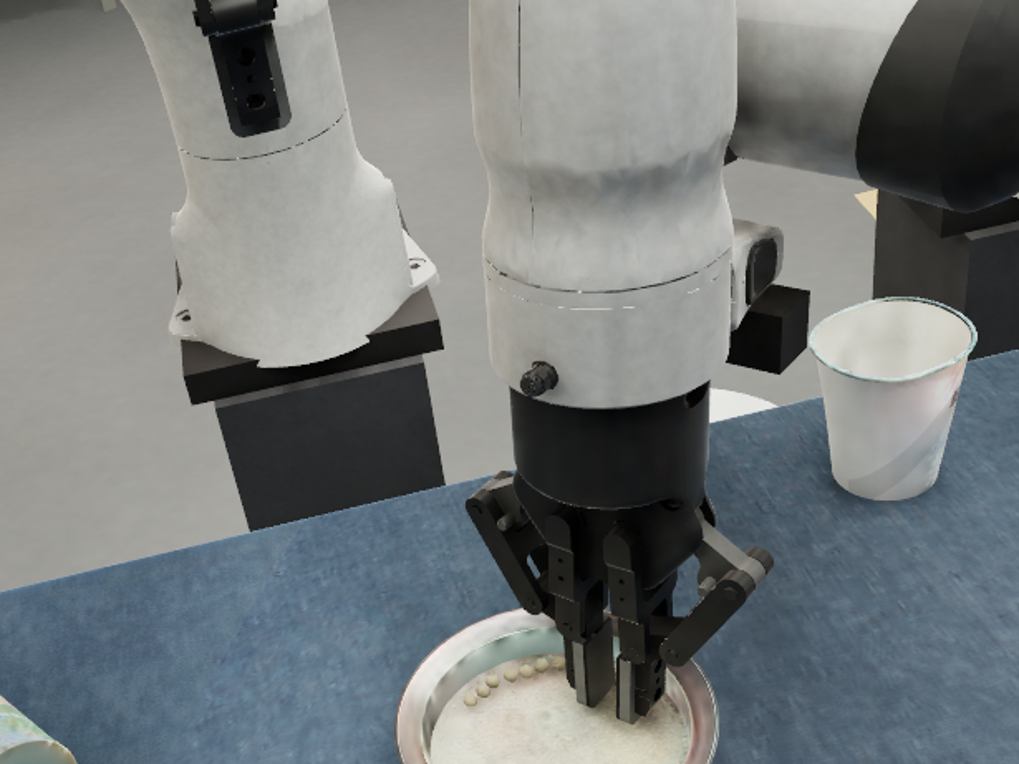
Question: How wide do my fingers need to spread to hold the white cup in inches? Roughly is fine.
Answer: 3 inches

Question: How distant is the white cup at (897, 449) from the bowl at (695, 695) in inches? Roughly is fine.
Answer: 8 inches

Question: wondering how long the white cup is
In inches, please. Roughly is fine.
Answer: 4 inches

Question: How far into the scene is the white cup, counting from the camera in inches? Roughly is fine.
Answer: 29 inches

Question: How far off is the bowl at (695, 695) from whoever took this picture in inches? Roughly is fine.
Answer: 24 inches

